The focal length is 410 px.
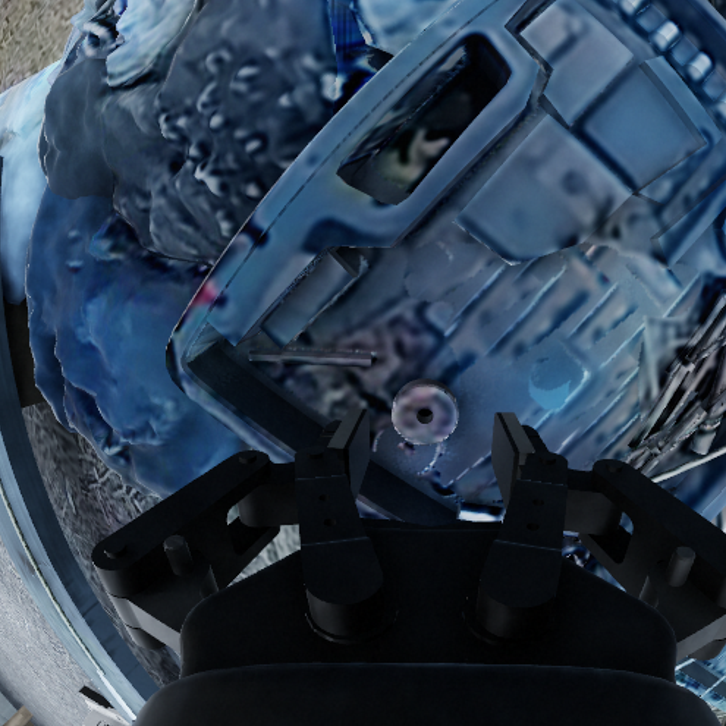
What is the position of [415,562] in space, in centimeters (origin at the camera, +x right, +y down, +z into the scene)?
(0.9, 3.7, 7.1)

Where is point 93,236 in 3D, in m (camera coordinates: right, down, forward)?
(-0.178, -0.076, 0.222)

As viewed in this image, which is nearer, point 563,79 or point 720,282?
point 563,79

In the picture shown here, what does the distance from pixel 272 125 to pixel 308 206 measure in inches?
1.96

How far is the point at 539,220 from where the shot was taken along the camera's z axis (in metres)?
0.161

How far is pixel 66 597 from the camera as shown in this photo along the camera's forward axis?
28.7cm

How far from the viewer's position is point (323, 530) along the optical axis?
73 millimetres

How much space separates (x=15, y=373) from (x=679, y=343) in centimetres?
50.2

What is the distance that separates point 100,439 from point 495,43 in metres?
0.314

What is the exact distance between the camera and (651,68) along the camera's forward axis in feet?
0.425

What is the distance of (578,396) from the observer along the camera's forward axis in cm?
18.8

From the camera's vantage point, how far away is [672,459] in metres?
0.189

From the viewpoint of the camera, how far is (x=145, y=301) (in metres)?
0.221

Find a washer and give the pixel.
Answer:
(427, 399)

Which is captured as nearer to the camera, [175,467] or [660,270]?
[660,270]

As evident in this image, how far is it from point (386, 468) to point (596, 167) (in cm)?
18.2

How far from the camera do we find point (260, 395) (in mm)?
203

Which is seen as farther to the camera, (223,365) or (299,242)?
(223,365)

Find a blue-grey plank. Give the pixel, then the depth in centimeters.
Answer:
[8, 407], 26.6 centimeters
